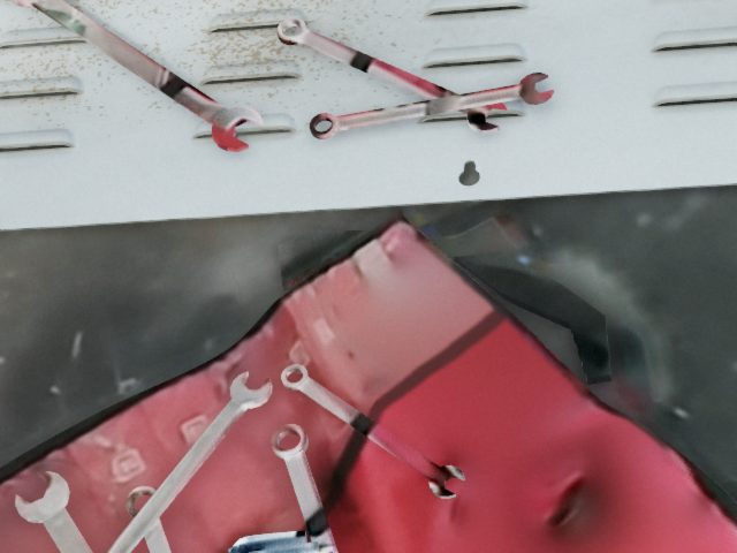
**Question:** What's the distance from my viewpoint to the open end wrench near (69, 542) (metres)?
**Answer:** 1.18

**Question:** Tell me how far into the scene pixel (333, 13) sits, measured from the camera. I need it in metres.
**Answer:** 1.37

**Question:** Give the 3D distance separating pixel (209, 74) and the open end wrench near (69, 542). I need it in metres.
**Answer:** 0.31

**Question:** Need depth of pixel (290, 303) from the camera. I need it in metres.
**Answer:** 1.25

**Question:** Estimate how far from the lens pixel (21, 456) is. I need it in metres.
**Answer:** 1.22

**Question:** Any idea how far pixel (333, 13) is from pixel (290, 303) (metres)?
**Answer:** 0.21

**Question:** How far from the camera would you say pixel (335, 270) is (metres)?
**Answer:** 1.25

